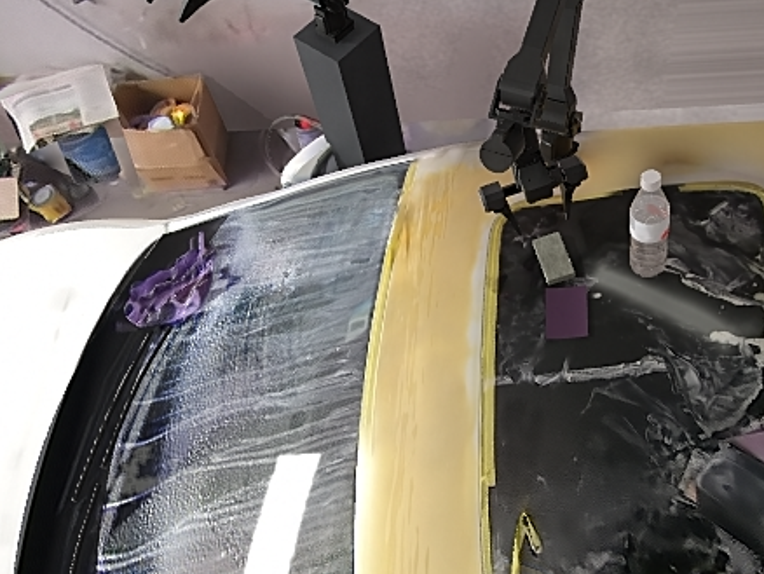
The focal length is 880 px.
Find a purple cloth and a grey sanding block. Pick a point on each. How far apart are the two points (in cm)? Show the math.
Purple cloth: pixel (192, 266), depth ≈ 215.1 cm
Grey sanding block: pixel (553, 259), depth ≈ 161.6 cm
Offset in the image plane ≈ 84.4 cm
Depth offset = 215.1 − 161.6 = 53.5 cm
Distance = √(offset in the image plane² + depth offset²) = √(84.4² + 53.5²) = 99.9 cm
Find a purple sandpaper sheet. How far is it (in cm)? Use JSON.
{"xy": [567, 323], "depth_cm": 156.0}
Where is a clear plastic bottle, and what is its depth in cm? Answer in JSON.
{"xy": [646, 205], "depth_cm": 142.4}
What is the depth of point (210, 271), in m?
2.104
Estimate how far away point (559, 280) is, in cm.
159.9
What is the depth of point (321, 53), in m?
1.945
